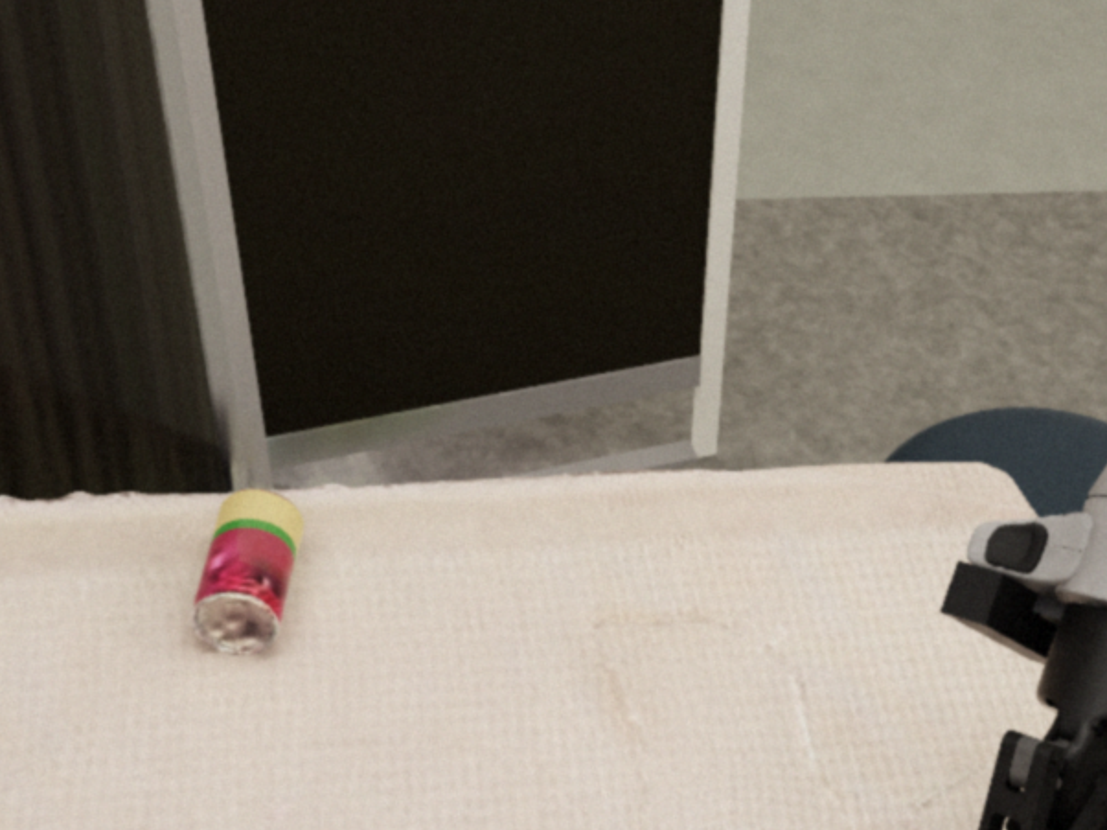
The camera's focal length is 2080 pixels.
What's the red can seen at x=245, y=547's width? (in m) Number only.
0.05
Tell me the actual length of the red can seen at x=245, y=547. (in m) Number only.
0.10
